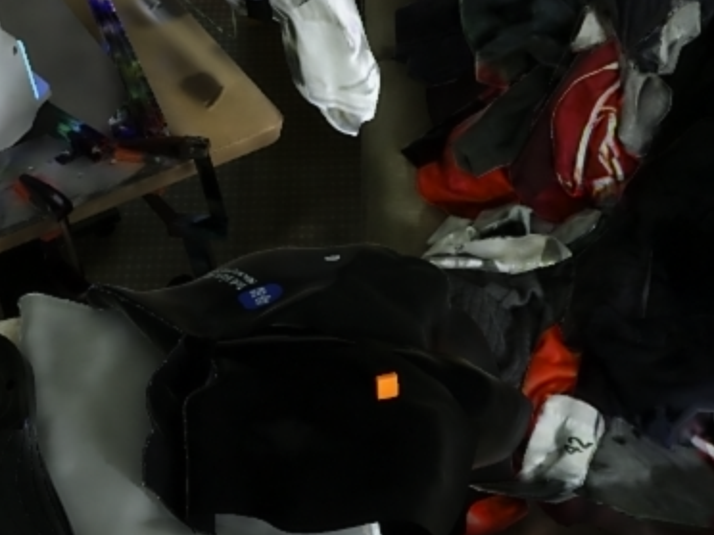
* **closer to viewer the surface at 452,432 vs the red clothing near 578,139:** surface at 452,432
* **the black garment near 292,417 z-depth (m):** 1.0
* **the surface at 666,361 depth estimate (m):** 1.5
